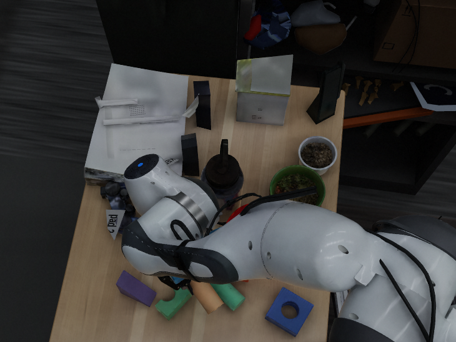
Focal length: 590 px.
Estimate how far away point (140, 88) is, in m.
1.453
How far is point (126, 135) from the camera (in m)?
1.417
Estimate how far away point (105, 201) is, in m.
1.431
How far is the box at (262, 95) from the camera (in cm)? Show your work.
Real size ≈ 16.6 cm
Edge pixels: (260, 124), (265, 57)
Size in the image = √((265 − 260)² + (124 − 57)²) = 67 px
Distance from the camera = focal length × real size / size in the image = 590 × 16.6 / 67 = 146.2 cm
